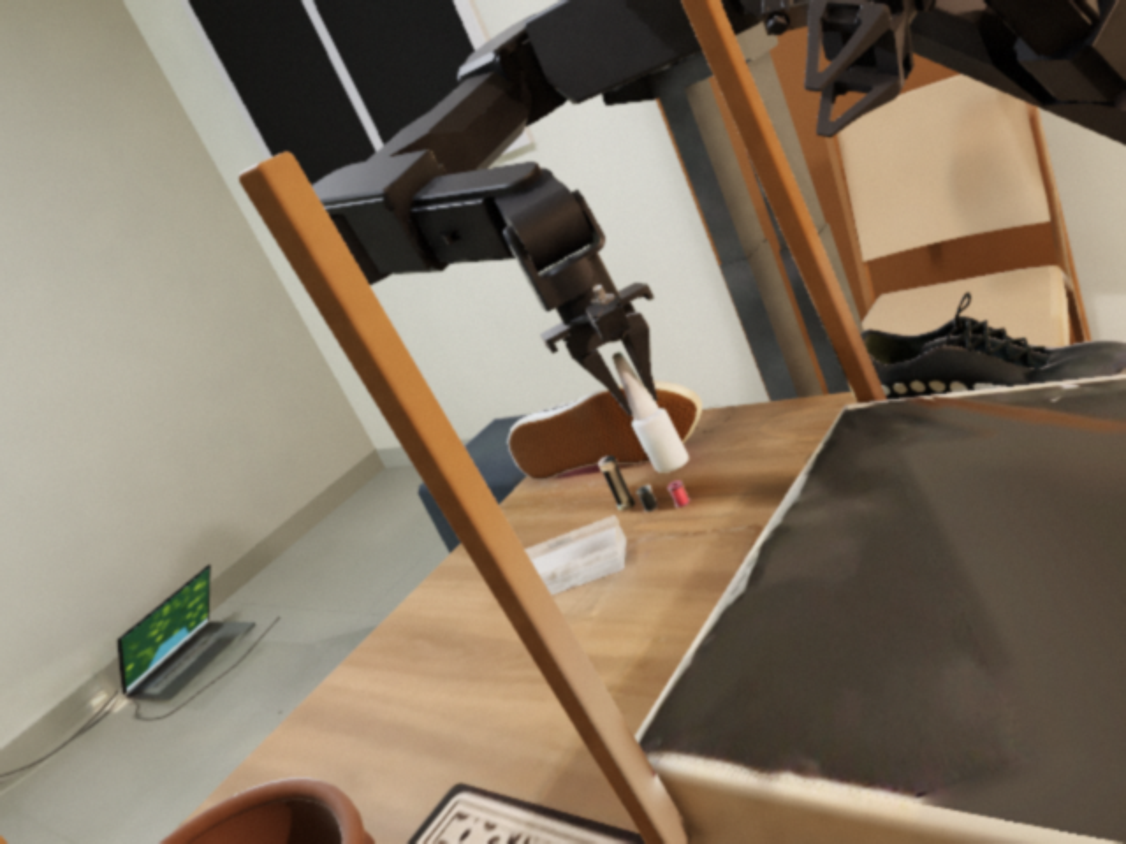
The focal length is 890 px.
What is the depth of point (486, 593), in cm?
97.2
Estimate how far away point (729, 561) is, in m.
0.831
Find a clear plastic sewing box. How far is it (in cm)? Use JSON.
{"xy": [599, 551], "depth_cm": 89.9}
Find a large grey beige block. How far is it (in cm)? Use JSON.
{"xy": [811, 695], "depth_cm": 50.8}
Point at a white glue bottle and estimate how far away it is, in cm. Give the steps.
Pixel: (655, 435)
Endpoints: (647, 416), (674, 469)
Size in pixels = sqrt((674 - 647)**2 + (469 - 416)**2) = 59 px
Actual size ~ 5.5 cm
Distance = focal length * actual size / size in pixels = 890 * 5.5 / 59 = 83.0 cm
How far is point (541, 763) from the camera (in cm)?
69.4
